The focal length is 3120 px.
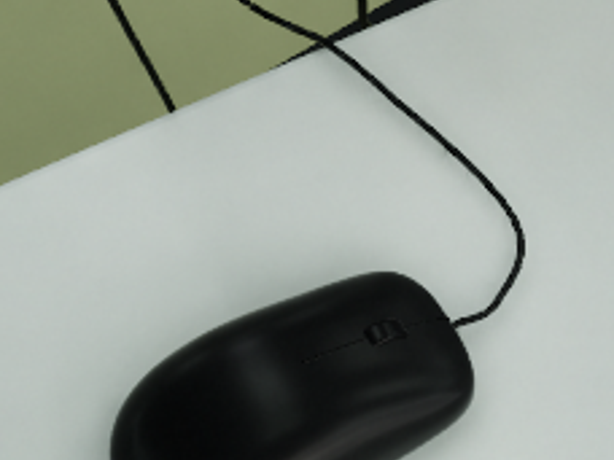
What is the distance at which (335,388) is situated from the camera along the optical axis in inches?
35.94

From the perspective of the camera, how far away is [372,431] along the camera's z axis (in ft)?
3.001

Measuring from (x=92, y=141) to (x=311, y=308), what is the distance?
0.932 meters

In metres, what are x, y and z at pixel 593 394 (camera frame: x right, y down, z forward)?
(0.086, 0.050, 0.942)

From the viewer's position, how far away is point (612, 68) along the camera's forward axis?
995 millimetres

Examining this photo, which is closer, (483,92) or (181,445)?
(181,445)

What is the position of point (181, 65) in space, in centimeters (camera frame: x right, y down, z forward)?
(-7.5, -9.8, 187.0)

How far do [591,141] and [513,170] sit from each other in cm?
2.7

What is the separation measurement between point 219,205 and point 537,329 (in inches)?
4.28

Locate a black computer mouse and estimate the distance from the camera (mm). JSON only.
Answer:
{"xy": [206, 410], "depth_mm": 913}

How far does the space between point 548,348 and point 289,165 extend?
4.09 inches

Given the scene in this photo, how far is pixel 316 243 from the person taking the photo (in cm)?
97.4

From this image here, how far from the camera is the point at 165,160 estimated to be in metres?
0.992

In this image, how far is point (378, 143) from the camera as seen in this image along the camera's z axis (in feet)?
3.244

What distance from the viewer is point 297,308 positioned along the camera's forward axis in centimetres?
93.0

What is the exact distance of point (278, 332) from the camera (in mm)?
922
